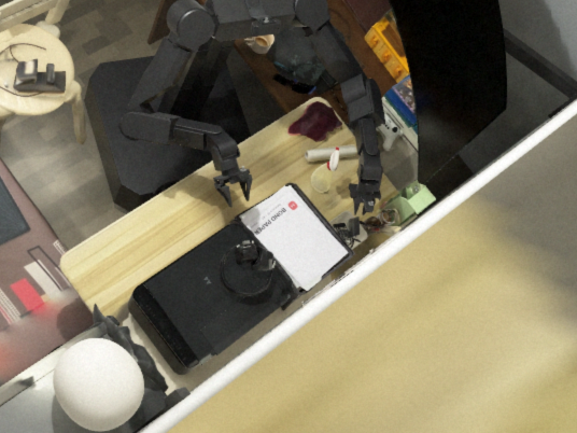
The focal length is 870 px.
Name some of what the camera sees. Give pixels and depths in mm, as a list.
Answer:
- black printer (195, 293): 2747 mm
- printed paper pack (300, 252): 2896 mm
- white sphere (103, 373): 2273 mm

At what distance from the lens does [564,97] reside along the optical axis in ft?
12.09

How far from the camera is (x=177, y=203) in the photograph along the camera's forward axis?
300.1 cm

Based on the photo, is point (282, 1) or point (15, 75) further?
point (15, 75)

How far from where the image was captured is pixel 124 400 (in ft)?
7.50

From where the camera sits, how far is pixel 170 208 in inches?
117.60

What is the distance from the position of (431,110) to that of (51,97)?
142.7 cm

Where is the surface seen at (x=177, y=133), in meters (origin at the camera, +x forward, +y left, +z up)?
(2.743, 0.350, 0.262)

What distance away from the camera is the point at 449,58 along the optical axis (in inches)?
119.77

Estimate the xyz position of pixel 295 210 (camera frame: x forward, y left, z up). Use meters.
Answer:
(2.956, -0.024, 0.020)

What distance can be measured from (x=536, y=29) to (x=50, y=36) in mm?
1965

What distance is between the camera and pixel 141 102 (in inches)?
107.87

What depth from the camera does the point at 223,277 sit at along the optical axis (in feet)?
9.00

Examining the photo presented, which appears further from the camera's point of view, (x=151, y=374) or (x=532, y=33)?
(x=532, y=33)

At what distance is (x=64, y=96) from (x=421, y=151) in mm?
1371

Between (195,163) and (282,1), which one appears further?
(195,163)

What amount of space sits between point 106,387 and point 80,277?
627mm

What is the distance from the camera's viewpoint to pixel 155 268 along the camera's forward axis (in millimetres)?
2897
